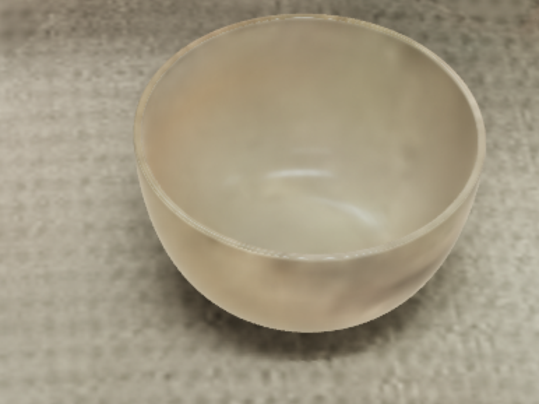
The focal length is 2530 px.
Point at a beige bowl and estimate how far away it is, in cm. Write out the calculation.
Position in the image: (360, 136)
Endpoints: (138, 173), (481, 173)
Size in pixels = 481 - 138 = 343 px
Real size ~ 11.1 cm
Distance from the camera = focal length * real size / size in pixels = 2530 * 11.1 / 343 = 81.9 cm
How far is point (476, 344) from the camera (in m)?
0.858
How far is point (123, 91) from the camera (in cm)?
93.5
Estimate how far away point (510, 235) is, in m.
0.894
